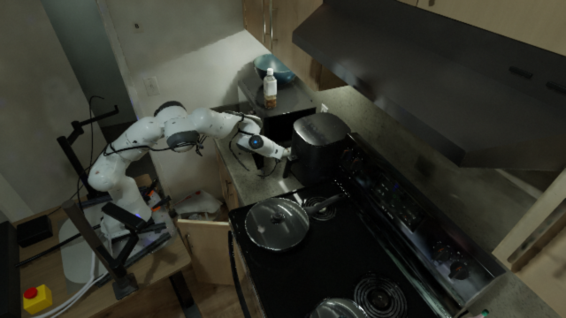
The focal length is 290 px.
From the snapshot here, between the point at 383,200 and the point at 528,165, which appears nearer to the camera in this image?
the point at 528,165

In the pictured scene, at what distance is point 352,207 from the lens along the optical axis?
1.378 meters

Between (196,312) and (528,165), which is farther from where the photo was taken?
(196,312)

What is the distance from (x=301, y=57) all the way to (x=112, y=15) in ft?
3.245

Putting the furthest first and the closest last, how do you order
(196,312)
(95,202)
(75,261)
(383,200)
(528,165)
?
1. (196,312)
2. (95,202)
3. (75,261)
4. (383,200)
5. (528,165)

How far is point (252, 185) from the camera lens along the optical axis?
61.30 inches

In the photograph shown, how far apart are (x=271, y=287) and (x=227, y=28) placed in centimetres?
140.1

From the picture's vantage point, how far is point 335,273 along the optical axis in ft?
3.737

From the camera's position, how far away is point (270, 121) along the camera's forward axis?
1581 mm

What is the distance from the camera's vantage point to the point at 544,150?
0.436m

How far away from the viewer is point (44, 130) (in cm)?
204.1

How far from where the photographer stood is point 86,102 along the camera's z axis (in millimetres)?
2297

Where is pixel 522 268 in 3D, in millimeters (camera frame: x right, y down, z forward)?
(454, 207, 556)

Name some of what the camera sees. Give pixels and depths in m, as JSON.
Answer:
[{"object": "oven door", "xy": [237, 280], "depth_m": 1.181}, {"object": "black air fryer", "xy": [321, 139], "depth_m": 1.393}, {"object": "clear glass pan lid", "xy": [286, 220], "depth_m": 1.200}]

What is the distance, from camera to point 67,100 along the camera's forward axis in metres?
2.151

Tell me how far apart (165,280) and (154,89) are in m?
1.289

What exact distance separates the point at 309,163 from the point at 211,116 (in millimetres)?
531

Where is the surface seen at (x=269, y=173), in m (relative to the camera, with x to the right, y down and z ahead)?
(-0.076, 0.081, 1.632)
